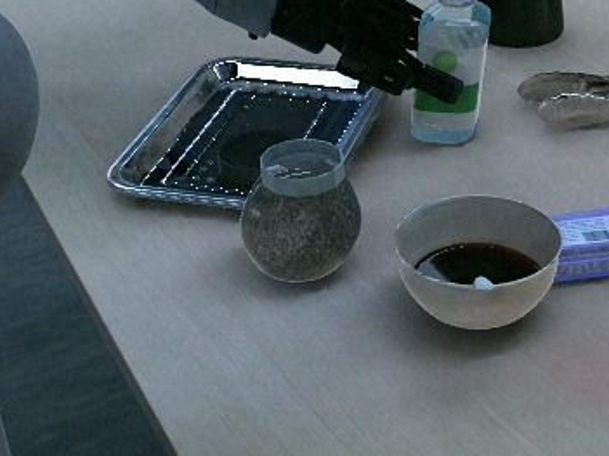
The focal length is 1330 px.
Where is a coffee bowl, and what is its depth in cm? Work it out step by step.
Pixel: (436, 262)
Edges: (392, 239), (553, 280)
Span in the image = sqrt((553 - 392)**2 + (280 - 239)**2) = 166 px
Physical span ~ 11.6 cm
Depth = focal length * physical span / span in the image = 1330 * 11.6 / 166 = 92.9 cm
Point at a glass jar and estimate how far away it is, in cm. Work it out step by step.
Pixel: (307, 175)
Edges: (281, 280), (327, 142)
Span in the image = sqrt((327 - 281)**2 + (280 - 142)**2) = 145 px
Physical span ~ 10.8 cm
Depth = focal length * physical span / span in the image = 1330 * 10.8 / 145 = 99.1 cm
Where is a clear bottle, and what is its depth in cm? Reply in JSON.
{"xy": [446, 23], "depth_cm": 109.8}
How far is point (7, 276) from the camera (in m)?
2.25
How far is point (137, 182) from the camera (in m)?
1.10
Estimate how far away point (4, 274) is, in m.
2.26
